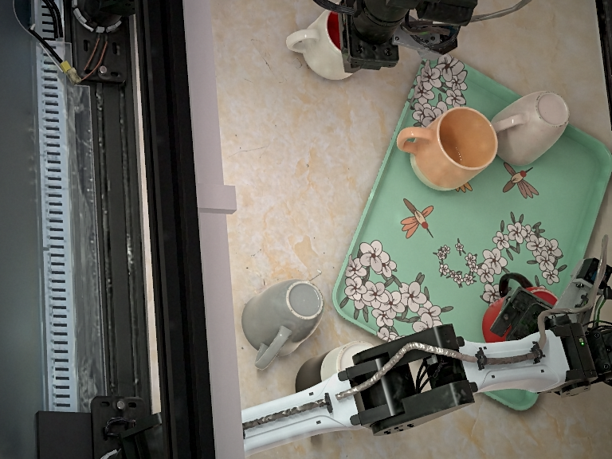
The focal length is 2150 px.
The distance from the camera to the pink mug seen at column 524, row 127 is 2.8 m.
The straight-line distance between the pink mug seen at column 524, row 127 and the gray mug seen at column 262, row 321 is 0.5 m.
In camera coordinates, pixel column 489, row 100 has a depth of 2.9 m.
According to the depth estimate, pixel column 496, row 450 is 2.8 m from the camera.
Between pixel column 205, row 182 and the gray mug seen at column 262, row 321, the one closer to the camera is pixel column 205, row 182.
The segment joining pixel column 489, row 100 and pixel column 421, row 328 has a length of 0.4 m.
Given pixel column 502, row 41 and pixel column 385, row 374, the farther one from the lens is pixel column 502, row 41.
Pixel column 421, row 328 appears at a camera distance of 2.8 m.
